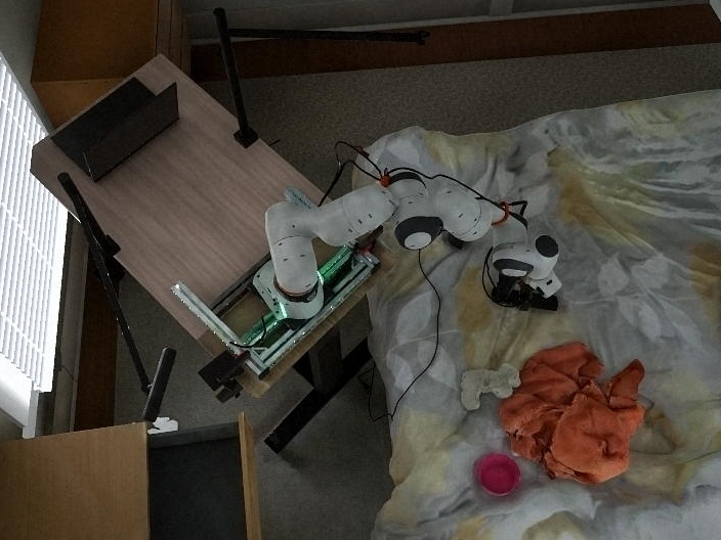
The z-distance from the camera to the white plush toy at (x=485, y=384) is 2.36 meters.
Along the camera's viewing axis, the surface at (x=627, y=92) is 3.76 meters out.
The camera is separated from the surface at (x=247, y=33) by 2.24 meters.
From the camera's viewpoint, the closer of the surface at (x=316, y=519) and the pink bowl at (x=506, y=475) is the pink bowl at (x=506, y=475).
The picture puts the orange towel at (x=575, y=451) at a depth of 2.26 meters.
